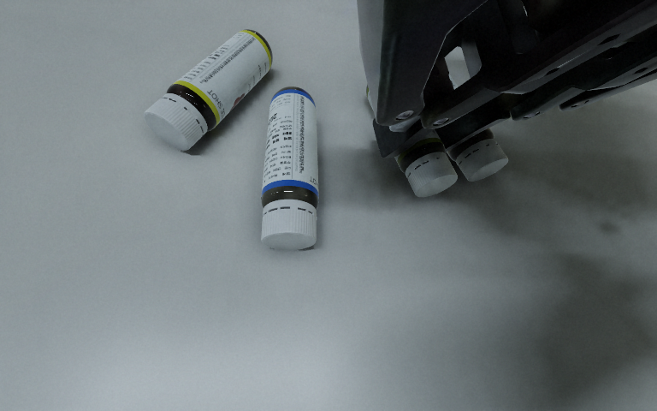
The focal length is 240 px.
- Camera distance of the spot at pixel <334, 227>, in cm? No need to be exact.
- I'd estimate 11 cm.
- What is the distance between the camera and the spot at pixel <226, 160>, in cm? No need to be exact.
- Approximately 12 cm.
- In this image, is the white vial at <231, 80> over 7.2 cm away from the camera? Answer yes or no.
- yes
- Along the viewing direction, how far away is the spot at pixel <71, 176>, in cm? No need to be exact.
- I'd estimate 10 cm.
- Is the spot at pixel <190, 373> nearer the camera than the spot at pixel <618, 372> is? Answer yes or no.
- yes
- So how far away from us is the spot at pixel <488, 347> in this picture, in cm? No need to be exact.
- Approximately 10 cm.
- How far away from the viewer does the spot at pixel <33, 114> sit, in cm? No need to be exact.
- Estimated at 11 cm.
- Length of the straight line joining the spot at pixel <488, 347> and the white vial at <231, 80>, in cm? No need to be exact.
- 17 cm or so.
